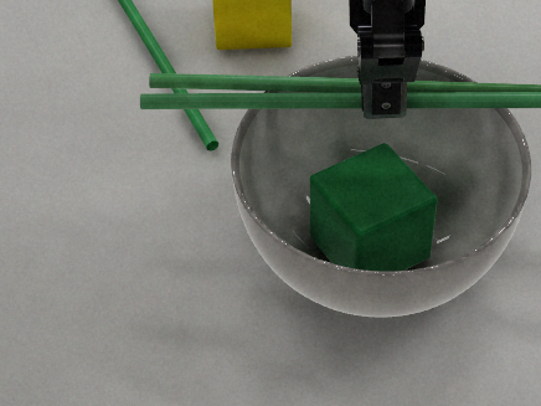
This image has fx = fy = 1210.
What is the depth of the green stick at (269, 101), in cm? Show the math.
Real size ≈ 11.1 cm
Endpoints: (140, 101), (361, 101)
Size in pixels = 361 − 140 = 221 px
Distance = focal length × real size / size in pixels = 1210 × 11.1 / 221 = 60.8 cm
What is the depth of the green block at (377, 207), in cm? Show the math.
Real size ≈ 6.8 cm
Endpoints: (310, 207), (436, 207)
Size in pixels = 436 − 310 = 126 px
Distance = focal length × real size / size in pixels = 1210 × 6.8 / 126 = 65.3 cm
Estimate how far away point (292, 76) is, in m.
0.66
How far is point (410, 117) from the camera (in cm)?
68.7
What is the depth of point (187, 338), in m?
0.64
